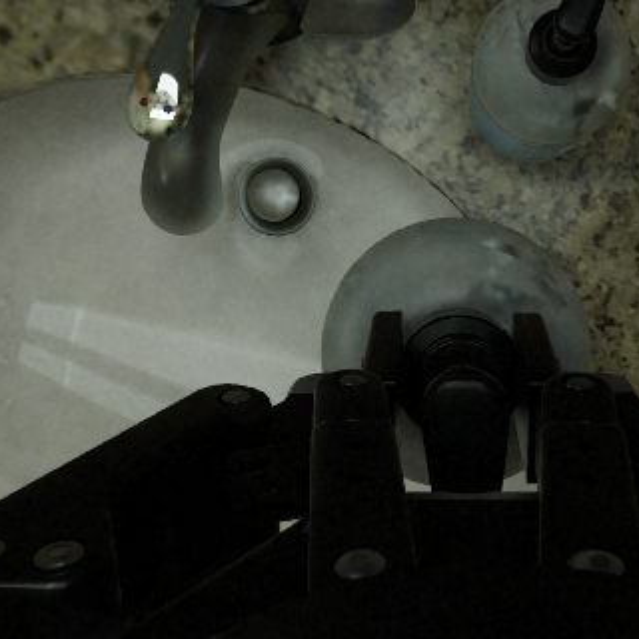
**How far does the sink drain stopper seen at <274, 204> lie from the point of view of this shot (inches)?**
Roughly 25.5in

**For my lab report, what is the width of the sink drain stopper seen at <274, 204> (inches)?**
Roughly 1.4in

